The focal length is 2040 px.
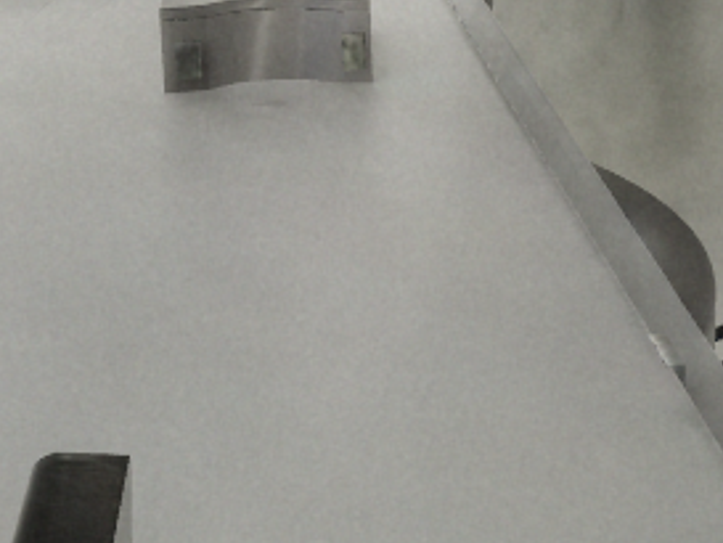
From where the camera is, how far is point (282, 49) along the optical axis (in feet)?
1.46

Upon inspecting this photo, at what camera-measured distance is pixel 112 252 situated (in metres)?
0.33

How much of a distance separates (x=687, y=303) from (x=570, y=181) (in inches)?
1.42

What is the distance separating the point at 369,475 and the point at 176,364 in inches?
1.86

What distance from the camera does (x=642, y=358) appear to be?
10.88 inches

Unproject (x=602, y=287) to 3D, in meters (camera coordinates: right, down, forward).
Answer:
(0.036, 0.002, 0.305)

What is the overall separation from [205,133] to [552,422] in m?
0.16

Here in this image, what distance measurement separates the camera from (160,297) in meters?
0.31

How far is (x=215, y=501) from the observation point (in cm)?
23.6

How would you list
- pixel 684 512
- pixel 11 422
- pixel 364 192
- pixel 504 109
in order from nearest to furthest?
pixel 684 512, pixel 11 422, pixel 364 192, pixel 504 109

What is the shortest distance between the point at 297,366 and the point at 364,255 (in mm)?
50

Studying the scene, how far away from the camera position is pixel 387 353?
11.07 inches

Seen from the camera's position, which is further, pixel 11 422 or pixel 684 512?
pixel 11 422

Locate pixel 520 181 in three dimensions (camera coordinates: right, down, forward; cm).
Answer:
(2.8, -1.6, 36.1)

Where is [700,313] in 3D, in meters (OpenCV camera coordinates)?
(0.063, 0.008, 0.381)

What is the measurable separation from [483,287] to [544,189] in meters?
0.05

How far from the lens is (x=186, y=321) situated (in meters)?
0.30

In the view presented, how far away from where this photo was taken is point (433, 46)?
1.553 ft

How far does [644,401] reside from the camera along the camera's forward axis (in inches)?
10.31

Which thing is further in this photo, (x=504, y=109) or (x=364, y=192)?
(x=504, y=109)

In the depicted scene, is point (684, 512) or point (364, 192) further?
point (364, 192)

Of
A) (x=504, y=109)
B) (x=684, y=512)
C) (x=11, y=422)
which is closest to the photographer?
(x=684, y=512)

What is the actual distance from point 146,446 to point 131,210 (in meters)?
0.11
